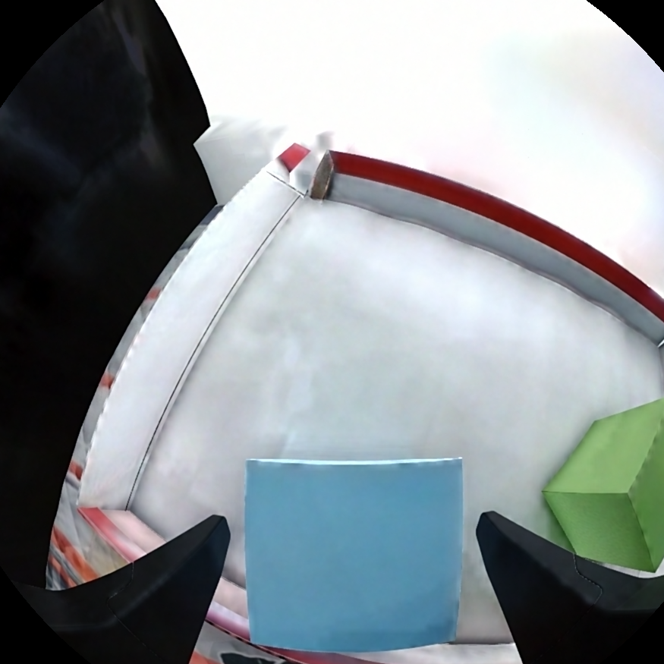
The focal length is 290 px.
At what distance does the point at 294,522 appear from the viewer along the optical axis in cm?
6.1

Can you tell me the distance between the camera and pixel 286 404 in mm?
133

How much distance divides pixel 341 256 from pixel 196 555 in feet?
0.533

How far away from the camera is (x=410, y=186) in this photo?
0.168 metres

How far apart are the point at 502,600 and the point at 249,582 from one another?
2.83 inches

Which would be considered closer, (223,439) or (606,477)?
(606,477)

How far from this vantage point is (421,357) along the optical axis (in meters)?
0.140

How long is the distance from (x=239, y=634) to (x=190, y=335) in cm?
14.3

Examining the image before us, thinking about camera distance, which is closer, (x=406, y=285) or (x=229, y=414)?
(x=229, y=414)

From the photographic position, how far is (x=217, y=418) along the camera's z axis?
0.131m

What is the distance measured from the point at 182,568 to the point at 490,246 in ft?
0.731

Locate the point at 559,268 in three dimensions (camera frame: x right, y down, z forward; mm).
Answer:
(160, -46, 153)

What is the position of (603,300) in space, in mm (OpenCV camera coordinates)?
(205, -25, 145)

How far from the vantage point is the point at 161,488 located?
0.378 ft

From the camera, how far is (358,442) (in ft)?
0.408

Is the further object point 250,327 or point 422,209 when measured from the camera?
point 422,209

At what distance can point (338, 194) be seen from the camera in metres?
0.191
